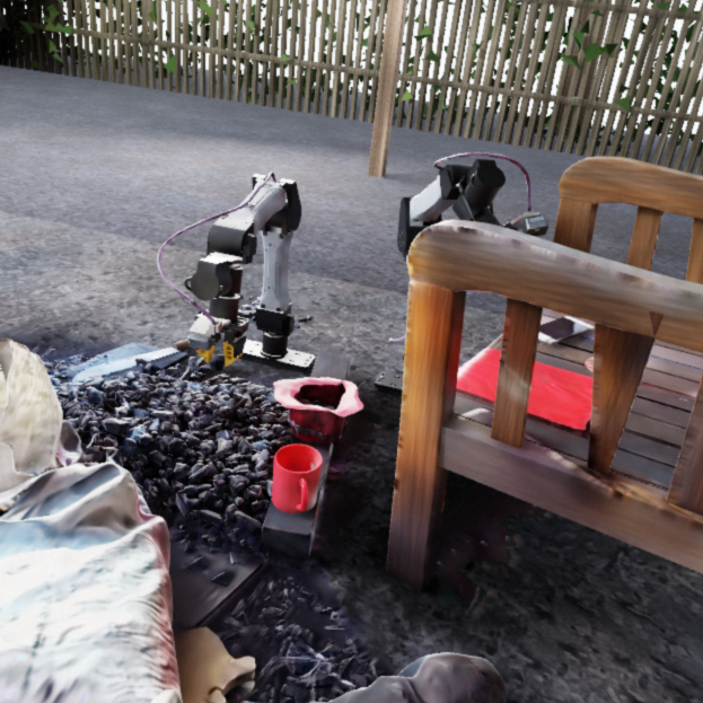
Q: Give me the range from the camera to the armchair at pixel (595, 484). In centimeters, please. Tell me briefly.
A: The camera is 86.8cm from the armchair at pixel (595, 484).
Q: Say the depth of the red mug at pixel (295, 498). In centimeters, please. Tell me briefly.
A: That's 114.6cm.
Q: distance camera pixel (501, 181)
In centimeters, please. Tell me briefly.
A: 126.3cm or so.
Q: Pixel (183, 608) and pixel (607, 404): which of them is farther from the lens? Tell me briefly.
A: Pixel (183, 608) is the farther one.
